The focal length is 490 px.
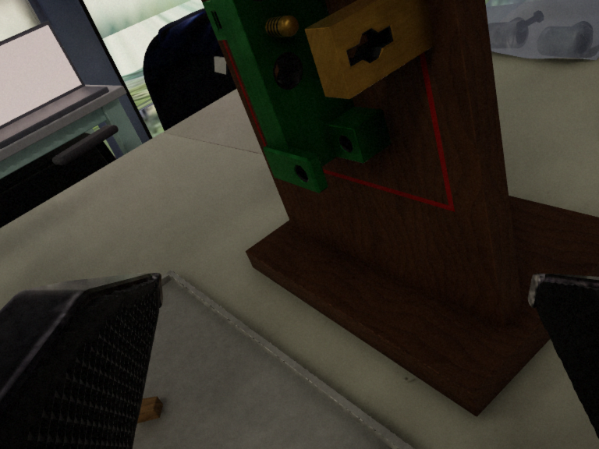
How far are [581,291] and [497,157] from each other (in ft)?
0.41

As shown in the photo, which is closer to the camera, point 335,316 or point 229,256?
point 335,316

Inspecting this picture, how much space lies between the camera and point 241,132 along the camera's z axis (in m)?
0.59

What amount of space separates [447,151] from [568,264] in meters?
0.10

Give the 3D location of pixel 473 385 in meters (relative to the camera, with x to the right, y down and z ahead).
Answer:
(0.071, 0.065, 0.205)

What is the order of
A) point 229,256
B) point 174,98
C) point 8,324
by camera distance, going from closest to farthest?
point 8,324 → point 229,256 → point 174,98

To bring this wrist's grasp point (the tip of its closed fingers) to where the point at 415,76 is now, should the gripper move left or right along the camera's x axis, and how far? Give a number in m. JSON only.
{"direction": "right", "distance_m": 0.033}

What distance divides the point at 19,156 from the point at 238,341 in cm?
125.6

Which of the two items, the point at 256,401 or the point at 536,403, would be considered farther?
the point at 256,401

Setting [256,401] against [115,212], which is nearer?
[256,401]

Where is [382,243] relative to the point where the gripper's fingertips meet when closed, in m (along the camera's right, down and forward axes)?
(0.036, 0.000, 0.181)

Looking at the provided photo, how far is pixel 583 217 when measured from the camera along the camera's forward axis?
10.42 inches

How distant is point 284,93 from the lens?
19.2cm

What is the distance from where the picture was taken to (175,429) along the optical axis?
247 mm

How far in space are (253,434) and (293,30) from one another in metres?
0.18

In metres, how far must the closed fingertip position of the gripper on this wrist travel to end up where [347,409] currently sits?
0.16

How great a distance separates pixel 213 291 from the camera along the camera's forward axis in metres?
0.34

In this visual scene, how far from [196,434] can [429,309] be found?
130 mm

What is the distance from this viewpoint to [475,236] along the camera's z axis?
7.98 inches

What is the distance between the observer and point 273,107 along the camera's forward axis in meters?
0.19

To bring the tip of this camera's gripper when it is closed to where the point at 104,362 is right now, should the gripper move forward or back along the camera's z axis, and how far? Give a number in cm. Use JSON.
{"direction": "back", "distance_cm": 3.1}

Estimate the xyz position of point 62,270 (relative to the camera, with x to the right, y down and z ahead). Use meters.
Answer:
(-0.221, 0.043, 0.446)

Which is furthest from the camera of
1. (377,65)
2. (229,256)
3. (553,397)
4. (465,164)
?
(229,256)

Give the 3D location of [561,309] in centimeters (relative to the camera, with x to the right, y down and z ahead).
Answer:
(3.9, 1.3, 7.5)

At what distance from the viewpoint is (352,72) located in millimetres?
147

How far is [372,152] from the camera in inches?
8.08
